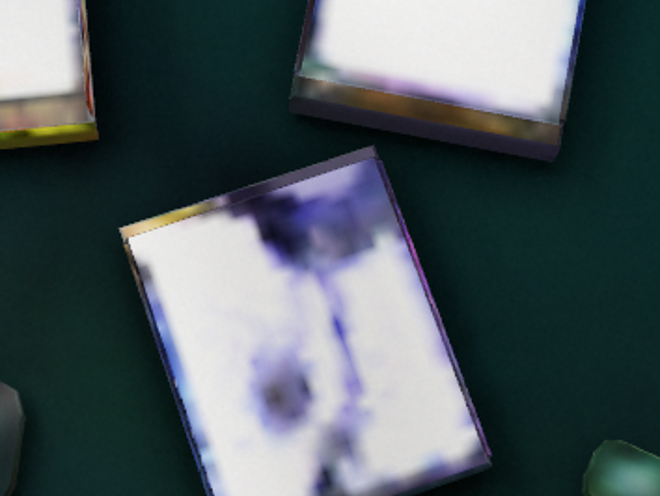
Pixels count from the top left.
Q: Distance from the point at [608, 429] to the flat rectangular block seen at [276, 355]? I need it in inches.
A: about 1.3 inches
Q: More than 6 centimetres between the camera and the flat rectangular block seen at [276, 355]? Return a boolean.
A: true
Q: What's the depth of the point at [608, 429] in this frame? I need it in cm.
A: about 13.7 centimetres
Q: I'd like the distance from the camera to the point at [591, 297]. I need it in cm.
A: about 14.1 centimetres
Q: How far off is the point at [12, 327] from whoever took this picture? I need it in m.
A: about 0.137 metres
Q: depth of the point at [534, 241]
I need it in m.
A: about 0.142 metres
